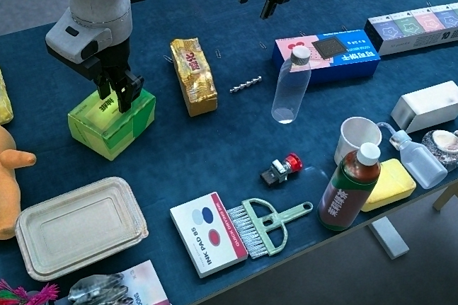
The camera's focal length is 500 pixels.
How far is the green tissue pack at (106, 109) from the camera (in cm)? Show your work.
Physical size ≈ 11.4 cm
Edge pixels: (91, 94), (135, 138)
Size in pixels = √((135 - 91)² + (138 - 94)²) = 62 px
Depth = focal length · physical size / size in pixels = 500 · 11.4 / 62 = 91.9 cm
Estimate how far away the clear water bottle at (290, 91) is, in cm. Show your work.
Physical size ≈ 5.2 cm
Edge pixels: (276, 87), (303, 95)
Size in pixels = √((303 - 276)² + (95 - 87)²) = 28 px
Depth = focal length · physical size / size in pixels = 500 · 5.2 / 28 = 92.9 cm
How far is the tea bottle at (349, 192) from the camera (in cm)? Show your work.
Physical size ≈ 6.5 cm
Edge pixels: (329, 182), (366, 200)
Size in pixels = √((366 - 329)² + (200 - 182)²) = 41 px
Depth = focal length · physical size / size in pixels = 500 · 6.5 / 41 = 79.3 cm
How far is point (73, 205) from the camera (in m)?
0.816
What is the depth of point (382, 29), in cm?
112.5
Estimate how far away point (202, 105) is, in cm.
98.4
